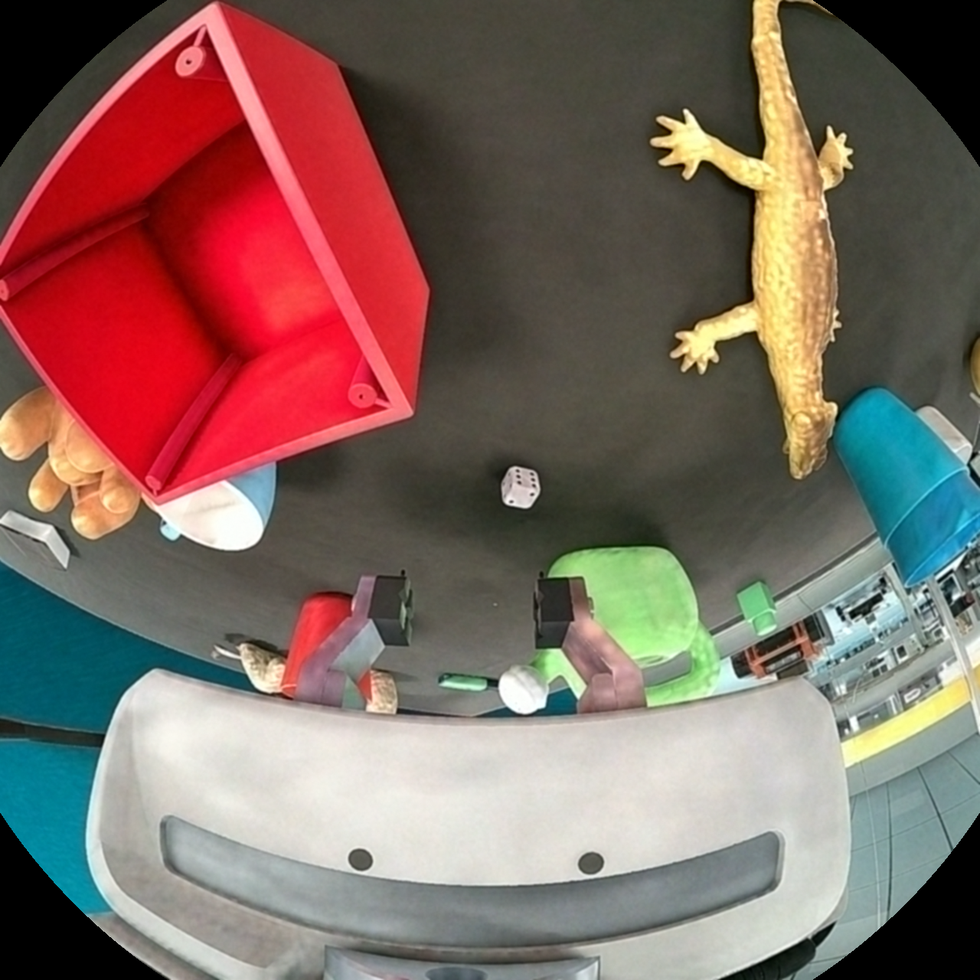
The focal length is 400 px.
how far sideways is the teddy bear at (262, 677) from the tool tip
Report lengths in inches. Left: 10.5in
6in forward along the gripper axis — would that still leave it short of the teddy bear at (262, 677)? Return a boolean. False
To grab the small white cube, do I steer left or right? Right
